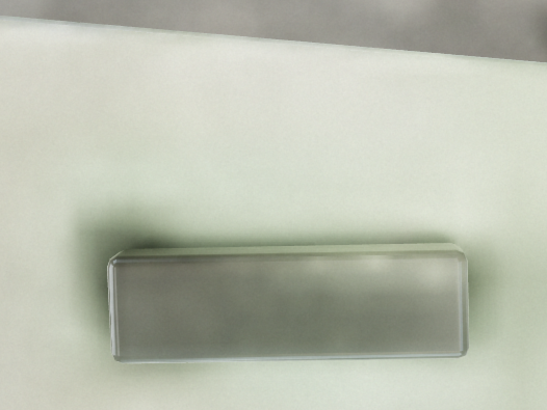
[request] Estimate depth: the short bar at pixel (337,302). A rough figure will do.
[reply] 0.20 meters.
[request] Give the depth of the surface at (153,231) relative to the camera. A rough figure will do.
[reply] 0.21 meters.
[request] How far would I have to move to get from the surface at (153,231) to the short bar at pixel (337,302) in a straight line? A rough figure will do.
[reply] 0.04 meters.
[request] From the camera, how far is the surface at (513,82)? A rough figure will do.
[reply] 0.21 meters.
[request] how far is it the surface at (465,108) to the surface at (513,82)
A rough figure will do.
[reply] 0.01 meters.
[request] Camera distance of the surface at (160,197)? A rough figure will do.
[reply] 0.21 meters.
